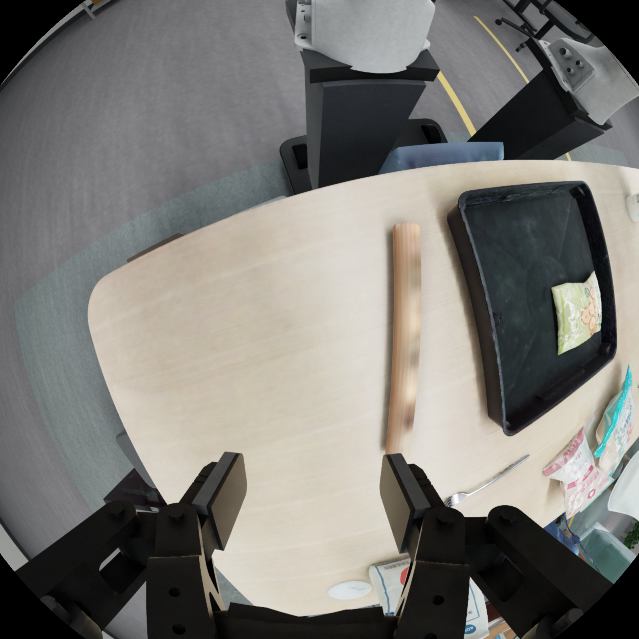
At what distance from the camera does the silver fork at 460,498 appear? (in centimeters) about 29 centimeters
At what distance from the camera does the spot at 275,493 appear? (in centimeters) about 28 centimeters
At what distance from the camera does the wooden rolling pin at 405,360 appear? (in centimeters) about 25 centimeters
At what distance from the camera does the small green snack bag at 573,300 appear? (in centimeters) about 25 centimeters
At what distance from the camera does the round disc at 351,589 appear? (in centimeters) about 30 centimeters
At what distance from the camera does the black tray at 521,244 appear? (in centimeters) about 26 centimeters
